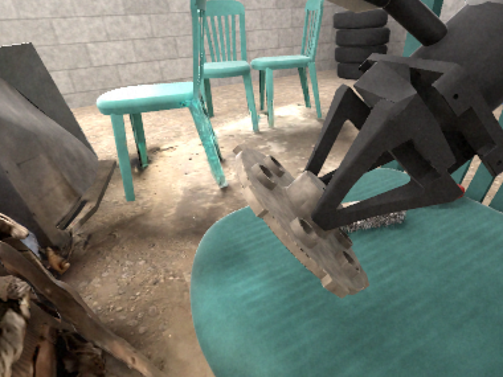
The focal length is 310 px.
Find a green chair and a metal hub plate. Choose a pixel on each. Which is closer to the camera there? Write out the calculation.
Green chair: at (154, 99), depth ≈ 116.6 cm
Metal hub plate: at (336, 266), depth ≈ 17.9 cm
Comparison: 17.9 < 116.6
Closer: metal hub plate
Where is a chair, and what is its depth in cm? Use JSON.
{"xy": [220, 70], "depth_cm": 180.5}
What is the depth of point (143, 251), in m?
0.984
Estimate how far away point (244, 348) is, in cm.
25.2
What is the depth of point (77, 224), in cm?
110.9
